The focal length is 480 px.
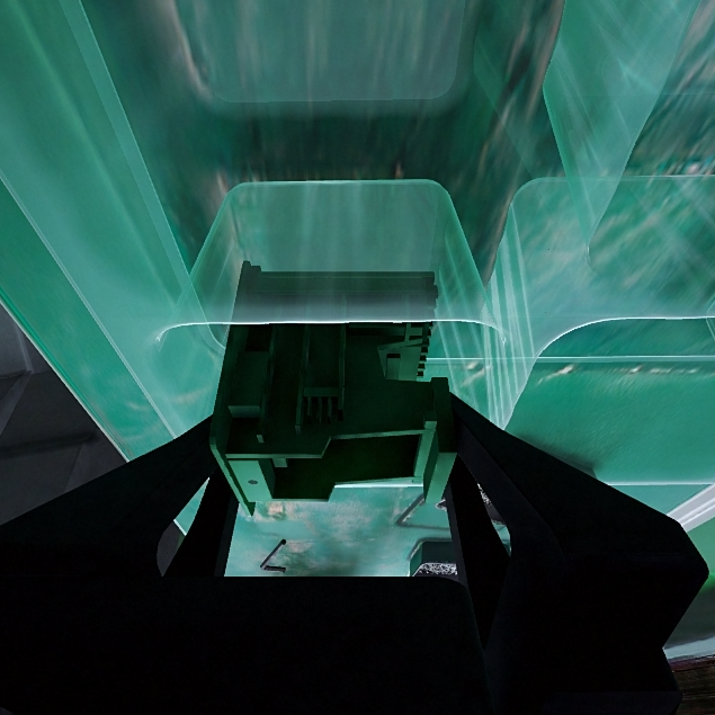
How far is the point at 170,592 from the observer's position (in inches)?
2.44

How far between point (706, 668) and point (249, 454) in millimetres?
1650

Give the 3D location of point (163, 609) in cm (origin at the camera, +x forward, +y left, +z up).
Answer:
(6.1, 2.4, -3.2)

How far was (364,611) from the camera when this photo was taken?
6.0 cm

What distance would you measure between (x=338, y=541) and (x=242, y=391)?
1.201ft

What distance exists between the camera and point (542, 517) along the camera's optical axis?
0.229ft

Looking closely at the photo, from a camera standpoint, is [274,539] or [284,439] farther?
[274,539]

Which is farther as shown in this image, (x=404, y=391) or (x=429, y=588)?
(x=404, y=391)

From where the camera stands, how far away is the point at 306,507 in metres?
0.378

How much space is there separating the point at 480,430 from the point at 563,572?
0.042 meters

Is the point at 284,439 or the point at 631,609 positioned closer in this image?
the point at 631,609

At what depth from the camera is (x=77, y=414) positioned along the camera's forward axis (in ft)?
1.776

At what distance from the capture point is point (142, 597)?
0.062m

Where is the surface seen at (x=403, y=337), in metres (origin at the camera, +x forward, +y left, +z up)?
(0.137, -0.013, 0.006)

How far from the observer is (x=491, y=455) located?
0.092 meters

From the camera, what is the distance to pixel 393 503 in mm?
373
